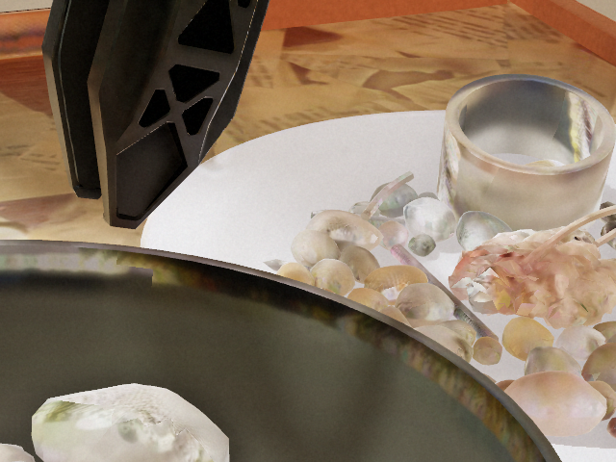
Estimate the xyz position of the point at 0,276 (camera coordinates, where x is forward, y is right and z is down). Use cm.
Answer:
(30.2, -5.1, 0.8)

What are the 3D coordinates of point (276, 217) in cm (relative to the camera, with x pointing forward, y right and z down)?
(43.1, -0.7, -0.3)

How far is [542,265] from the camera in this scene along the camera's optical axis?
395mm

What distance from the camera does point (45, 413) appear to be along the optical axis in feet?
0.961

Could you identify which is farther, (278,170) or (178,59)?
(278,170)

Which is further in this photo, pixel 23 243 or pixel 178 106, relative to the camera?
pixel 178 106

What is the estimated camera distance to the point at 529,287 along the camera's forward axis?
1.283 ft

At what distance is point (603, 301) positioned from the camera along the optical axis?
39.6 cm

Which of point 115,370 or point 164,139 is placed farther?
point 164,139

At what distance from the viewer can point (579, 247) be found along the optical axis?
1.317 ft

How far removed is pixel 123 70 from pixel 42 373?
0.062 meters

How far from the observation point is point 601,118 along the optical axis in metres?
0.441

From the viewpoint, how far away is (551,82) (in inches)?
17.81

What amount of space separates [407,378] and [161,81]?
0.084 meters

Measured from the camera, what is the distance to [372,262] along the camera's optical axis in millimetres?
410

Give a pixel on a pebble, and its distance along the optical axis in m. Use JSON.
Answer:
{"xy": [445, 226], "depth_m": 0.429}

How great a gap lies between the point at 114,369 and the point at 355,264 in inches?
4.46

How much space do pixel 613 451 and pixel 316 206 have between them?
132 mm
